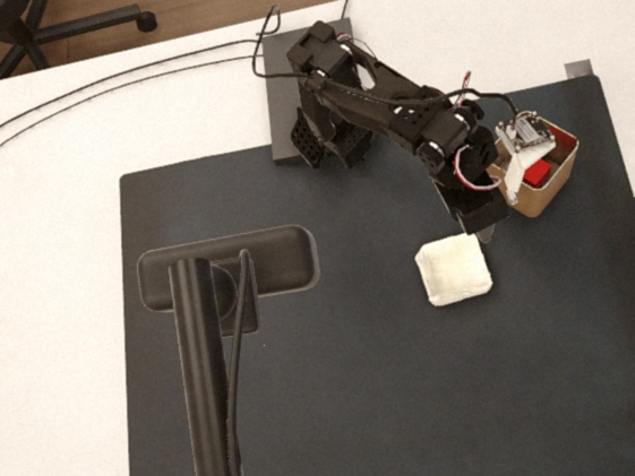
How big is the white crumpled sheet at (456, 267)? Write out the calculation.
Physical size ≈ 7.2 cm
Edge pixels: (423, 279), (483, 259)
Apparent size = sqrt((483 - 423)^2 + (279 - 259)^2) = 63 px
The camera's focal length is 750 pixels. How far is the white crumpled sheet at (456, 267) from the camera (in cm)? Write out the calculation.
Distance = focal length * physical size / apparent size = 750 * 7.2 / 63 = 85.7 cm
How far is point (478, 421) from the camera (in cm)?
82.4
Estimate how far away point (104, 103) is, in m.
1.087
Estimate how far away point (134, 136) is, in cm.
105.6
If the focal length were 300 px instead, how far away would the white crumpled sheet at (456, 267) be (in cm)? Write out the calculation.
Distance = focal length * physical size / apparent size = 300 * 7.2 / 63 = 34.3 cm
